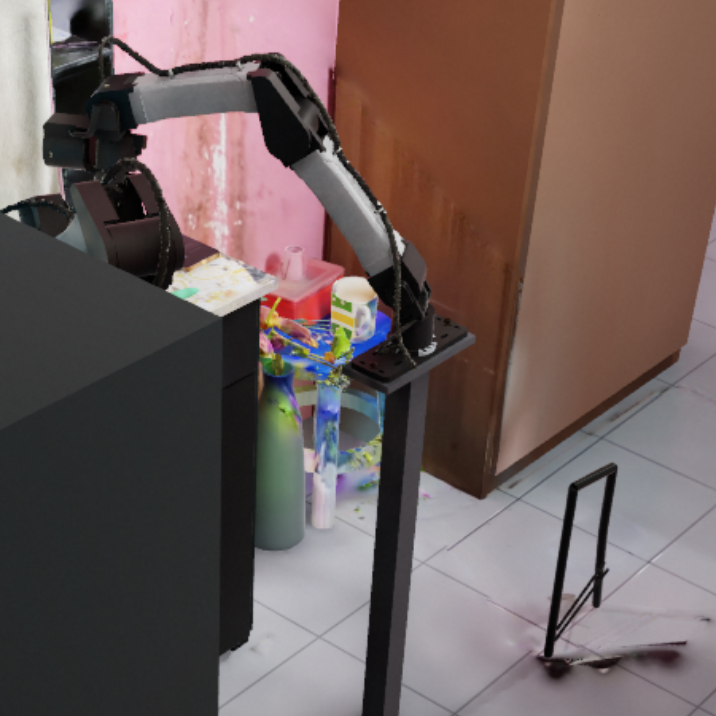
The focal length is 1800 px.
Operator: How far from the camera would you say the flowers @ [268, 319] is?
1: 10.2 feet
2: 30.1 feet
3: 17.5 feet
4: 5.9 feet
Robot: 1
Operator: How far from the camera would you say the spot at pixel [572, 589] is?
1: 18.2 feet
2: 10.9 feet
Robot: 2
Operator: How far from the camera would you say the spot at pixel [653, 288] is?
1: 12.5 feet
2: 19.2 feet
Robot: 1
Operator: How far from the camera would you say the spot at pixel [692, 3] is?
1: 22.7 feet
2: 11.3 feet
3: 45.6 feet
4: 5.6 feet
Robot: 2
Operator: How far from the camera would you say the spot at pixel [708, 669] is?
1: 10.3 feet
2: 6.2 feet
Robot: 1
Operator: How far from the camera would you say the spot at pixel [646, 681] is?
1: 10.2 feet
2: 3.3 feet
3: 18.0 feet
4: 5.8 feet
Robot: 1
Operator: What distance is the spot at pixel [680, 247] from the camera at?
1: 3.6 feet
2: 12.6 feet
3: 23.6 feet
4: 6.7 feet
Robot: 2
